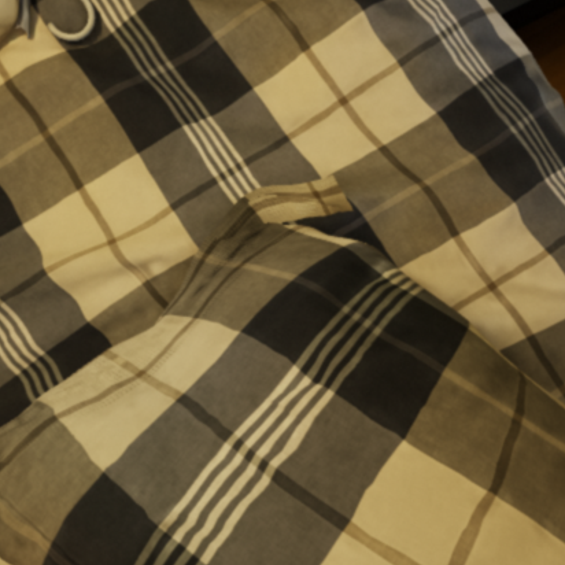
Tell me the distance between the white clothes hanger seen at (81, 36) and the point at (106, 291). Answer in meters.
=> 0.304
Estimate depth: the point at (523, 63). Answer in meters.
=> 0.654
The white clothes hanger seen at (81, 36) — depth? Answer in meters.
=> 0.629
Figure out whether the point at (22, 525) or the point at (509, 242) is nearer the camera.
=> point at (22, 525)
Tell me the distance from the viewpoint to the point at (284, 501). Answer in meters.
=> 0.353
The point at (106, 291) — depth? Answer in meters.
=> 0.593
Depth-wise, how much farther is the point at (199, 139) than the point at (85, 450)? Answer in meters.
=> 0.223
